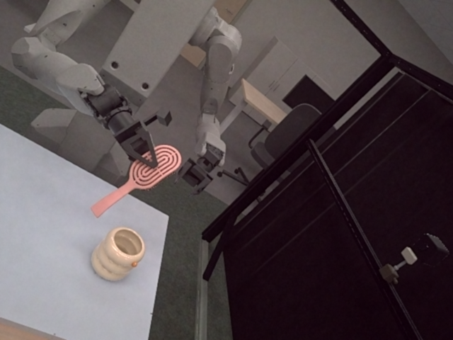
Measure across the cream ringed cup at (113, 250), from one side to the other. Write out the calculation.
Physical span: about 10.7 cm
Edge pixels: (101, 240), (134, 267)
Apparent span = sqrt((134 - 101)^2 + (267 - 240)^2) = 43 px
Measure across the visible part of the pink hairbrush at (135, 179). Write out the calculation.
Physical span: about 22.4 cm
Edge pixels: (91, 210), (178, 151)
Apparent span = sqrt((178 - 91)^2 + (210 - 151)^2) = 105 px
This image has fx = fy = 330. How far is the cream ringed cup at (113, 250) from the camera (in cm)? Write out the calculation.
Distance from the camera = focal length * physical span / apparent span = 330 * 10.7 / 43 = 82.1 cm
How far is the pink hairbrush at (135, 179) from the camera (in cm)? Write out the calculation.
Distance from the camera = focal length * physical span / apparent span = 330 * 22.4 / 105 = 70.4 cm
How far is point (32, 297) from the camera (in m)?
0.668
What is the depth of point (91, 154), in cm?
137.6
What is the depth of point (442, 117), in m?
1.372
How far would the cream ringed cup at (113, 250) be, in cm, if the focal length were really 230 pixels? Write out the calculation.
Distance from the camera = focal length * physical span / apparent span = 230 * 10.7 / 43 = 57.2 cm
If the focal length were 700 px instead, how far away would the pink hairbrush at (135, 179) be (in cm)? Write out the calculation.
Distance from the camera = focal length * physical span / apparent span = 700 * 22.4 / 105 = 149.3 cm
